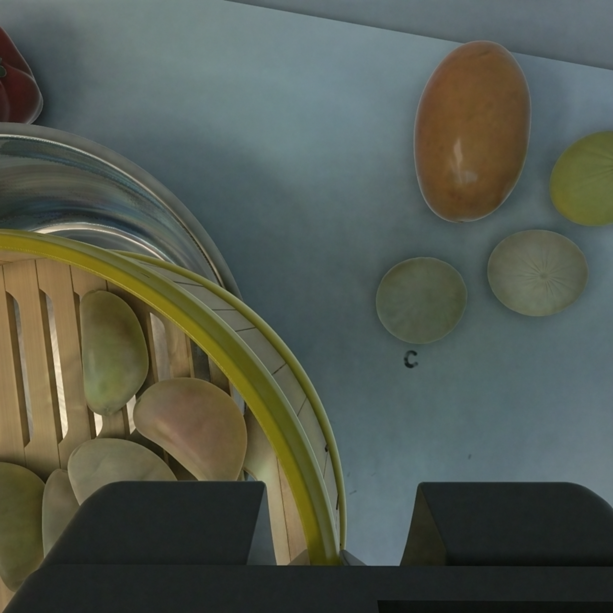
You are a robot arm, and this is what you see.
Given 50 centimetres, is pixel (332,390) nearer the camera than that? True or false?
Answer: true
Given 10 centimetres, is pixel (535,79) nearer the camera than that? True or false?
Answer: false
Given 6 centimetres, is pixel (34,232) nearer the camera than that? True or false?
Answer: false
